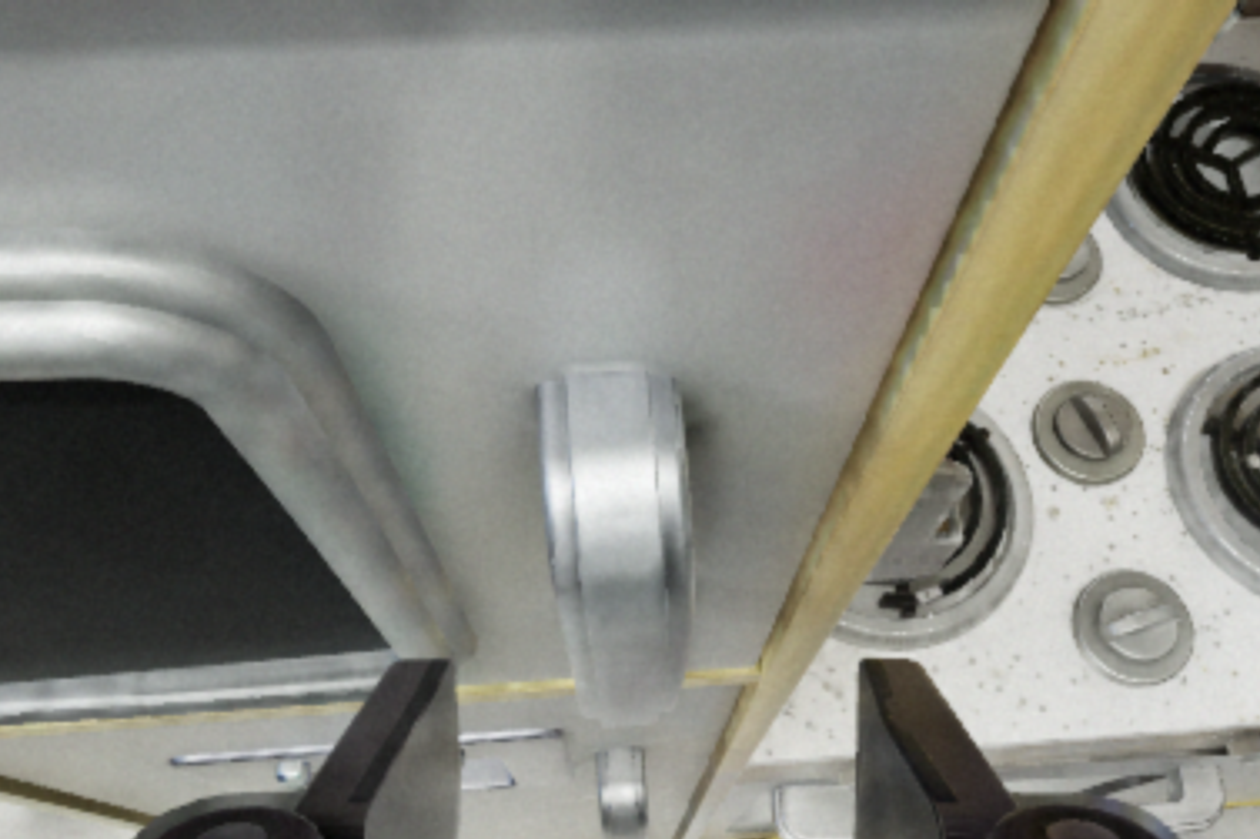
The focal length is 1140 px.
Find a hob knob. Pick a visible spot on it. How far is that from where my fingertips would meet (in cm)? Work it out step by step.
Where the fingertips would meet: at (655, 748), depth ≈ 12.4 cm
Hob knob: at (1121, 626), depth ≈ 48.9 cm
Ahead = object depth - fingertip depth = 48.9 - 12.4 = 36.5 cm
Right of the fingertips ≈ 19.9 cm
Down from the fingertips ≈ 1.6 cm
Straight-line distance = √(ahead² + right² + down²) = √(36.5² + 19.9² + 1.6²) = 41.6 cm
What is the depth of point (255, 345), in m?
0.121
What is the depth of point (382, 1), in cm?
8.6
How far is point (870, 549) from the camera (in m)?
0.214
